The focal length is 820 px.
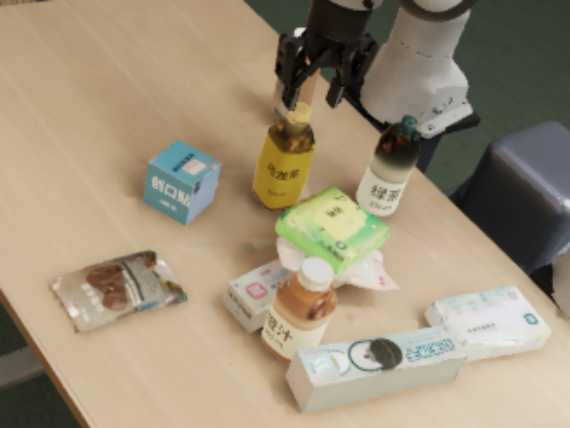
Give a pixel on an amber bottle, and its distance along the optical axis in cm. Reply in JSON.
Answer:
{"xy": [290, 316], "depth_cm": 96.9}

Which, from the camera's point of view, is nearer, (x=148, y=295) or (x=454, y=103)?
(x=148, y=295)

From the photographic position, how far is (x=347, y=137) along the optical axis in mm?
1408

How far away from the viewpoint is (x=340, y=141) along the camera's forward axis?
1396mm

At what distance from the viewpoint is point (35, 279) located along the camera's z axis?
3.380 feet

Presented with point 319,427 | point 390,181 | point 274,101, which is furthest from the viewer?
point 274,101

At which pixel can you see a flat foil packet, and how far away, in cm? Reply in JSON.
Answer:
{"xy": [106, 291], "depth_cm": 101.8}

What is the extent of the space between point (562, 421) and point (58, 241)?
2.311ft

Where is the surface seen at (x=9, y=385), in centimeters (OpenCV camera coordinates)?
(-58.1, 36.3, 174.7)

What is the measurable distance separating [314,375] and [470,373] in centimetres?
25.5

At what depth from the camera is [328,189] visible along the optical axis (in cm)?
115.4

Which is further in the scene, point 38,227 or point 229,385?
point 38,227

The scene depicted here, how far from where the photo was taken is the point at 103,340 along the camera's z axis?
0.986 m

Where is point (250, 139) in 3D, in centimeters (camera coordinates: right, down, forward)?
(-5.5, -11.8, 133.9)

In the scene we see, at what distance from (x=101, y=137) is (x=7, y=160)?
0.143 metres

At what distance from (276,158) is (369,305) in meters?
0.243

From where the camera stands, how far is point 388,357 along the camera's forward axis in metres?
0.995

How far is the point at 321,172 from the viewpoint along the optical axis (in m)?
1.322

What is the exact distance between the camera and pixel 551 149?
148.3 centimetres

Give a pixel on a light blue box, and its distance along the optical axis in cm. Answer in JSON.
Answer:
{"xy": [175, 177], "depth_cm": 111.8}
